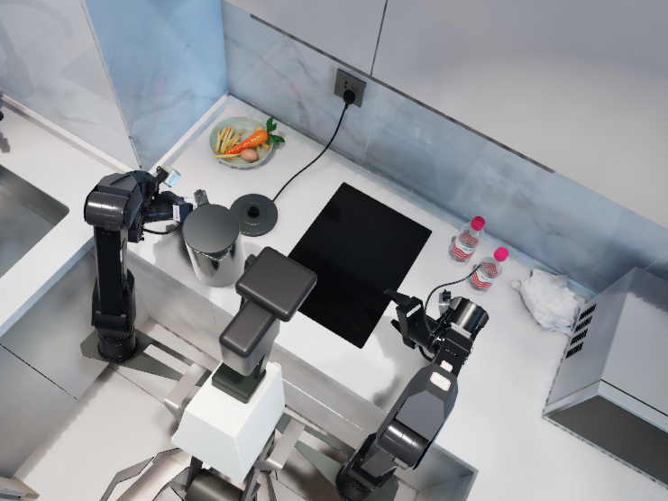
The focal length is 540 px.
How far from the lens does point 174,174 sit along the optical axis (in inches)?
50.71

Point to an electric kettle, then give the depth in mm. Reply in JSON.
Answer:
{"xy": [224, 244], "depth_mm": 1261}

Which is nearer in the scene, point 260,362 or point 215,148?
point 260,362

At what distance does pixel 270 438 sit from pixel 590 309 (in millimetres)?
895

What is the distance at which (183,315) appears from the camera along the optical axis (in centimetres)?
184.8

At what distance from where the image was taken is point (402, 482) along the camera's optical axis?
2067 mm

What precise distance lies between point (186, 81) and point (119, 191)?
568mm

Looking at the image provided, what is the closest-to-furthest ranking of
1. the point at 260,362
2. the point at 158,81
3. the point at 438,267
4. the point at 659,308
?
the point at 260,362, the point at 659,308, the point at 158,81, the point at 438,267

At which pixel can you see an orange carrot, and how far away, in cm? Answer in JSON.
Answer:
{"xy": [243, 145], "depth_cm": 164.2}

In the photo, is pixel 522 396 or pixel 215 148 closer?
pixel 522 396

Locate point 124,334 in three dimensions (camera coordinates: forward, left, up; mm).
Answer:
(1219, 470, -190)

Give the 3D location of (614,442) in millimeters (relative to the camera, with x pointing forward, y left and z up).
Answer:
(1265, -660, -453)

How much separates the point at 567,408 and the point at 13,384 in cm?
150.8

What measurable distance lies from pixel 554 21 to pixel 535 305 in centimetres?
97.8

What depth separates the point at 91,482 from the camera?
77.22 inches

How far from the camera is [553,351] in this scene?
1.47 metres

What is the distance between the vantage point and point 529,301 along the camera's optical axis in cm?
150.2

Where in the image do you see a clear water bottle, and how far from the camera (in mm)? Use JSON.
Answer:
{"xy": [493, 267], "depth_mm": 1387}

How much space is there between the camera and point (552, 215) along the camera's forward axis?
139.2 cm

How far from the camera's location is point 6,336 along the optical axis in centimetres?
143.3
